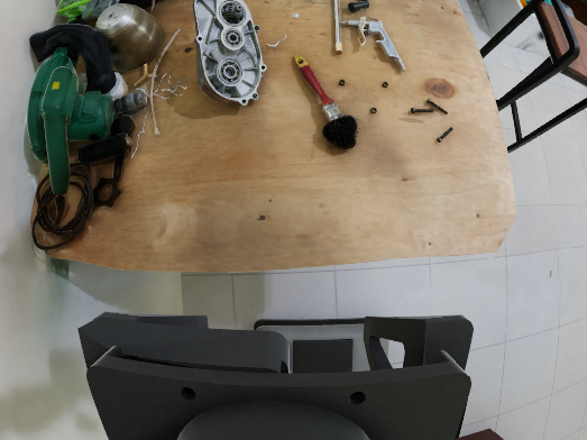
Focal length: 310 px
Is the metal casting near [217, 26] more distant from the camera than 0.3 meters? Format: JSON -> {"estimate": true}
Is pixel [217, 414] more distant from the camera than 0.03 meters? Format: JSON -> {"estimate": true}
Is the brush near [345, 137] more distant from the camera than 0.8 meters? Format: JSON -> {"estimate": false}
Is pixel [245, 72] more distant from the camera than 0.65 meters? Format: JSON -> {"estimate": false}
Is the black cloth near [80, 37] more distant from the camera than 0.2 meters? Format: JSON -> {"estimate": true}
Is the black cylinder near [121, 126] more distant from the camera than 0.9 meters? Format: JSON -> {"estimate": false}
